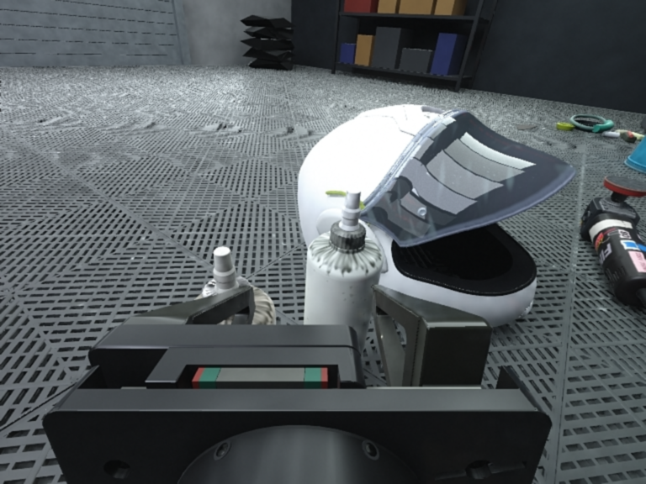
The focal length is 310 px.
Say how much deeper the surface at <255, 97> sits than the surface at <369, 168>. (Unit: mm) 1416 millimetres
Say how much deeper the surface at <281, 148> sits than the surface at <299, 365>. (Unit: mm) 938 millimetres
Say how much deeper the green ring seen at <591, 128> sits than the black motorized polisher seen at <625, 266>. (Unit: mm) 1002 millimetres
